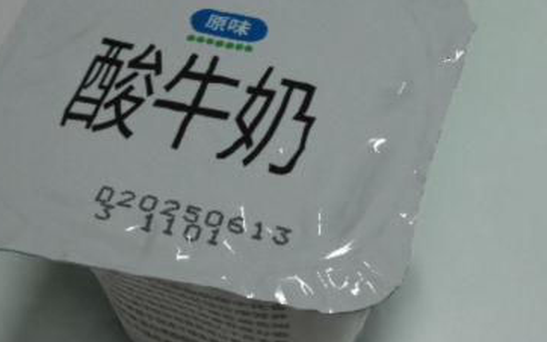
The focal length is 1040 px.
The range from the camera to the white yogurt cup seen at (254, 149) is 0.144 m.
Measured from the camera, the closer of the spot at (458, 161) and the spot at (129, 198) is the spot at (129, 198).
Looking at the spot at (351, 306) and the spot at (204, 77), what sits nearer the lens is the spot at (351, 306).
